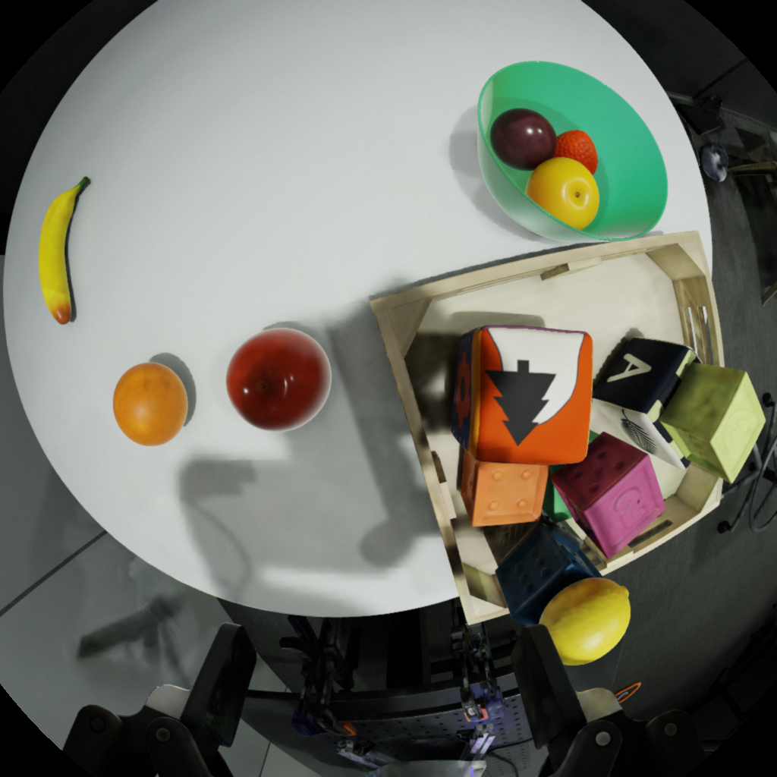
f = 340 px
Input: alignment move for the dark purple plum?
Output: Right by 10.1 centimetres, up by 23.0 centimetres
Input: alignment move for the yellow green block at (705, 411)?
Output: Right by 20.1 centimetres, up by 4.9 centimetres
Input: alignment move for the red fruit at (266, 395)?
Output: Left by 7.6 centimetres, up by 4.4 centimetres
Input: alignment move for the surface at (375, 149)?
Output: Left by 0.9 centimetres, up by 23.8 centimetres
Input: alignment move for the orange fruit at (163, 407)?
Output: Left by 17.4 centimetres, up by 3.0 centimetres
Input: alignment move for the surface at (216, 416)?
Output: Left by 15.3 centimetres, up by 0.6 centimetres
